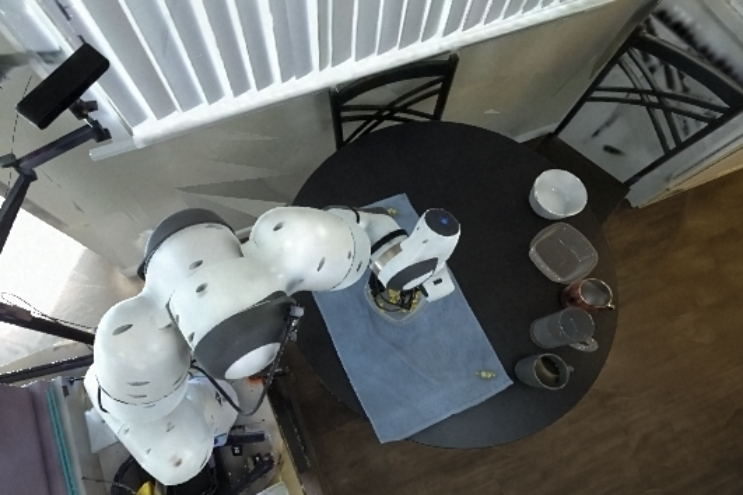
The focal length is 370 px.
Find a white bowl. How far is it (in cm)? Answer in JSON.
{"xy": [552, 183], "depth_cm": 121.0}
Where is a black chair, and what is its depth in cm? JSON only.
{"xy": [613, 195], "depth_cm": 160.3}
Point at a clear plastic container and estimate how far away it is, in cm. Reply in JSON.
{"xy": [556, 244], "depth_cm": 116.9}
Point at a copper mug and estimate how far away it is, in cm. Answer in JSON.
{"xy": [593, 298], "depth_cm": 108.6}
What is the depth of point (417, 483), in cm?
163.0
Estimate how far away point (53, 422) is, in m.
0.861
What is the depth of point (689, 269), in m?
1.940
